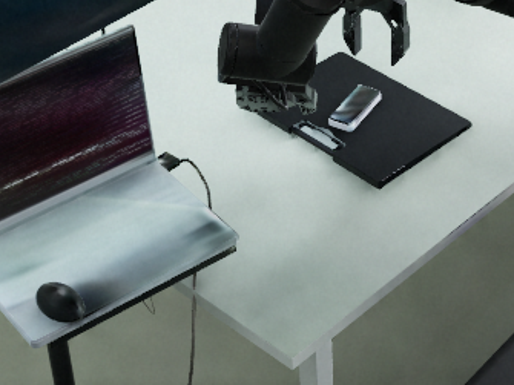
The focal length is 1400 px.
Query: narrower than 0.043 m, the black mouse? Reply YES or NO.
Result: NO
